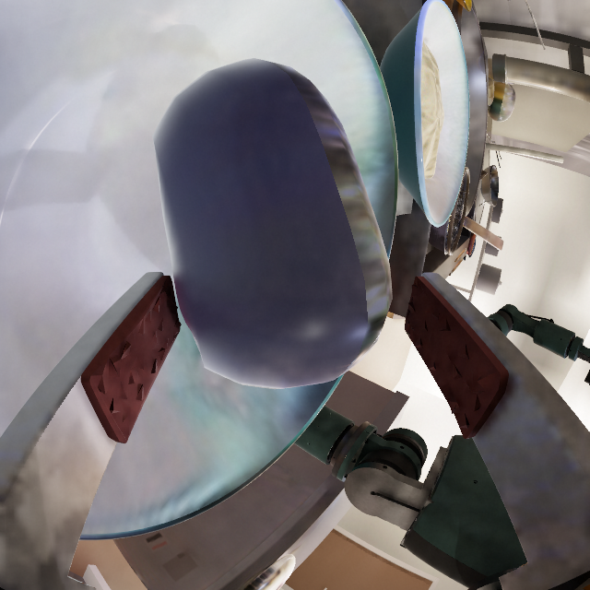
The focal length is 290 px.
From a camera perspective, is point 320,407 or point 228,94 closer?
point 228,94

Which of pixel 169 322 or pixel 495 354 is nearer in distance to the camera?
pixel 495 354

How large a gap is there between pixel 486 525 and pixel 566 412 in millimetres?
410

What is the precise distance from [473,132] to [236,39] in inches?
45.57

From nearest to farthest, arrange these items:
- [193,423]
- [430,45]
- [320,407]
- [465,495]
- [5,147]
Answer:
[5,147] → [193,423] → [320,407] → [430,45] → [465,495]

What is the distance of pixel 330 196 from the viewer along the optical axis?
0.05m

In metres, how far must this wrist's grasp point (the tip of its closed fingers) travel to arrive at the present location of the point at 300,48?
0.10

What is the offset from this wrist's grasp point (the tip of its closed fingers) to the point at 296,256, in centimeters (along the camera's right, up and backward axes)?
(0.1, 0.9, 2.5)

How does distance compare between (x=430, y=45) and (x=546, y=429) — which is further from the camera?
(x=430, y=45)

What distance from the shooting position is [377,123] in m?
0.13

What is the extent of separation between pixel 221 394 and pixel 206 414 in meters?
0.01

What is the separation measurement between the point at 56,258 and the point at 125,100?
0.07 meters

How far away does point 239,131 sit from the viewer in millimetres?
49

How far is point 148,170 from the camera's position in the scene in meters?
0.11

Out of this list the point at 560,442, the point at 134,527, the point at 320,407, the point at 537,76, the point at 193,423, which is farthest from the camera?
the point at 537,76

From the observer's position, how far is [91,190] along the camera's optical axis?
0.302ft

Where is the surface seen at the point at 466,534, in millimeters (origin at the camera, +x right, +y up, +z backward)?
(224, -313, -247)

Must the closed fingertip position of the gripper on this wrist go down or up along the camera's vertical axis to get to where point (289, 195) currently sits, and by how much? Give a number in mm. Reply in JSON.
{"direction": "up", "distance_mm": 20}

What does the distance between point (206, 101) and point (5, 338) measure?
95mm

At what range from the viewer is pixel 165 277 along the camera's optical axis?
0.225 ft

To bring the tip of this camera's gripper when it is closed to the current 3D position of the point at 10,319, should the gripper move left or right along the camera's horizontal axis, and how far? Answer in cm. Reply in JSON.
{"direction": "left", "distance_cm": 9.6}

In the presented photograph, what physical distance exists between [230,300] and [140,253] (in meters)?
0.10

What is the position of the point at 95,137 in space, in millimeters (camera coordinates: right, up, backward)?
(-73, 58, -80)

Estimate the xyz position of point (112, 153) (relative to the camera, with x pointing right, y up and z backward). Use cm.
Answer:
(-7.2, 5.6, -9.1)

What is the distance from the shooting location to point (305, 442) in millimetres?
502

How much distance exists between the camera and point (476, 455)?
0.37 meters

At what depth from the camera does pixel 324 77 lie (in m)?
0.11
